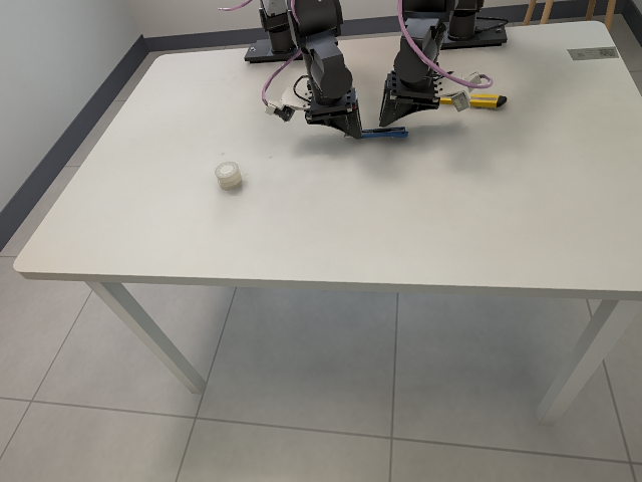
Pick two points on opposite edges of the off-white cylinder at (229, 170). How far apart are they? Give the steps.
True size ≈ 4.7 cm
Opposite edges: (216, 177), (238, 166)
Size in pixels = √((238 - 216)² + (177 - 166)²) = 25 px
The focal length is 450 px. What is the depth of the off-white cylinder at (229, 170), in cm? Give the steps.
Depth = focal length × true size / size in pixels = 450 × 4.7 / 25 = 84.6 cm
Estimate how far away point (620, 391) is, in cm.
125.2
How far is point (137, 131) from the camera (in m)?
1.094
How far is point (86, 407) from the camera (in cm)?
146.6
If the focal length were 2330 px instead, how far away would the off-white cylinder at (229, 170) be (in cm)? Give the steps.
Depth = focal length × true size / size in pixels = 2330 × 4.7 / 25 = 438.0 cm
